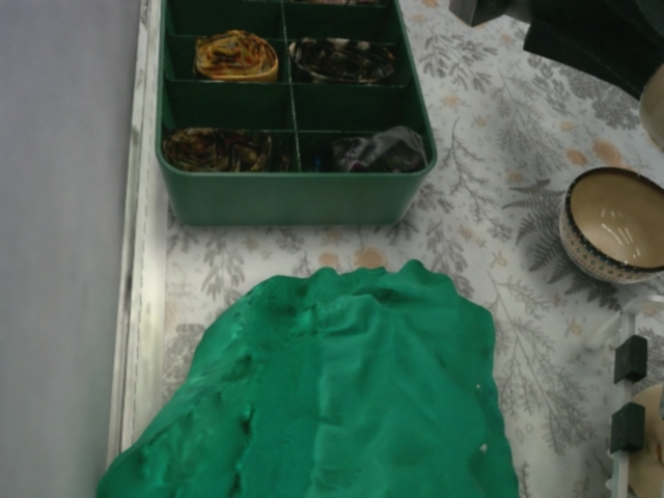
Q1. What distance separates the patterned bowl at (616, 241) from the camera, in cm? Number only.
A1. 64.4

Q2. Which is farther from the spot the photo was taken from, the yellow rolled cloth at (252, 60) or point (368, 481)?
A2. yellow rolled cloth at (252, 60)

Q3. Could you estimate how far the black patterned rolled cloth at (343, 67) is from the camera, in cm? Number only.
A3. 64.5

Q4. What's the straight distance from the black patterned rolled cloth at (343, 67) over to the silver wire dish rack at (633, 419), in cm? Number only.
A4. 39.8

